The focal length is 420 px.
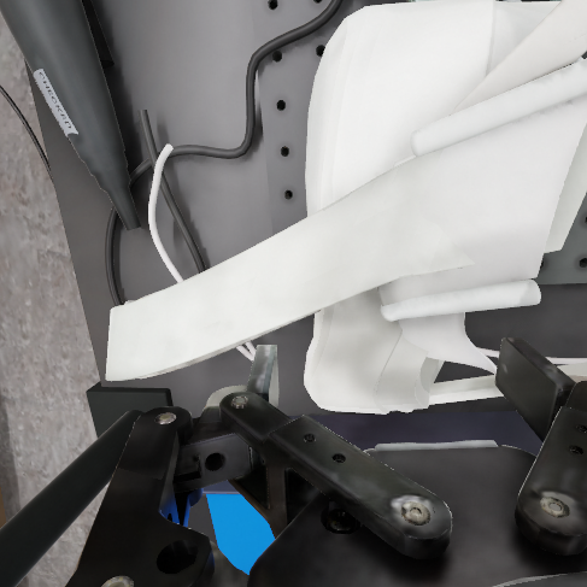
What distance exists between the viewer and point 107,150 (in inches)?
10.75

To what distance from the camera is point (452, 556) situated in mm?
68

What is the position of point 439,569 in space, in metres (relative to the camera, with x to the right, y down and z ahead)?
(0.025, 0.046, 0.066)

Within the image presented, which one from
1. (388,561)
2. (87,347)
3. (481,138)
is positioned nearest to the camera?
(388,561)

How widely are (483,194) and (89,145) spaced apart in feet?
0.760

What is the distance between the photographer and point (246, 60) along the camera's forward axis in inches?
10.66

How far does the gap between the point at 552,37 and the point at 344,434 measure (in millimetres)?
241

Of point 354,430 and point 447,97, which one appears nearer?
point 447,97

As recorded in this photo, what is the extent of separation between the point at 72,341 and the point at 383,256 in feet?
4.275

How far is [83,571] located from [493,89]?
17.2 centimetres

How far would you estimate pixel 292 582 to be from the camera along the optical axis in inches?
2.57

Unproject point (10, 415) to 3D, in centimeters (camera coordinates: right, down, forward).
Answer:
(-91.5, 40.5, 138.3)

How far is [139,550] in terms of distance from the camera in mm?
71

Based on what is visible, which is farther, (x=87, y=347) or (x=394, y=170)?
(x=87, y=347)

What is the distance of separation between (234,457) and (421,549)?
0.060 meters

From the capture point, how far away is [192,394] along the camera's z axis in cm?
34.0

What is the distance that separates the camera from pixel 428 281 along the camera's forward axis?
0.166m

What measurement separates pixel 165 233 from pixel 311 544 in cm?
26.9

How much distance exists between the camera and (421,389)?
198mm

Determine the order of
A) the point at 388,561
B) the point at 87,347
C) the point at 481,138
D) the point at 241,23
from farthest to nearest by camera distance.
the point at 87,347 > the point at 241,23 > the point at 481,138 > the point at 388,561

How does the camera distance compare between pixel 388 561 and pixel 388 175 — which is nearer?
pixel 388 561

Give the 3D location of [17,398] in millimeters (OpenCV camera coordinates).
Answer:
(-874, 343, 1359)

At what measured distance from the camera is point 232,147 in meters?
0.285
